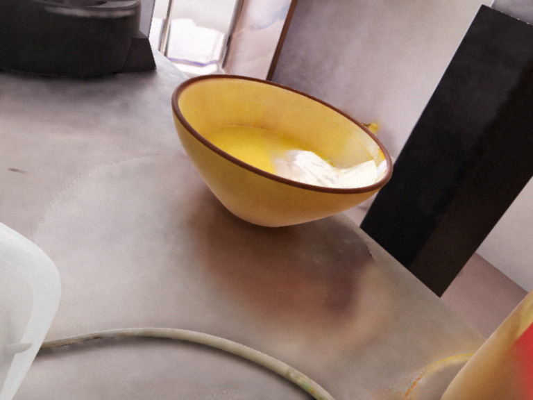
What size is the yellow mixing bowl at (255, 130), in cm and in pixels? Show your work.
Physical span ≈ 15.3 cm
Edge pixels: (172, 115), (372, 195)
Span in pixels = √((372 - 172)² + (195 - 115)²) = 215 px
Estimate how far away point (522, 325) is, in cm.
20.8
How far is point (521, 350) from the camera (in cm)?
19.7
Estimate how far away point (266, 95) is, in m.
0.438
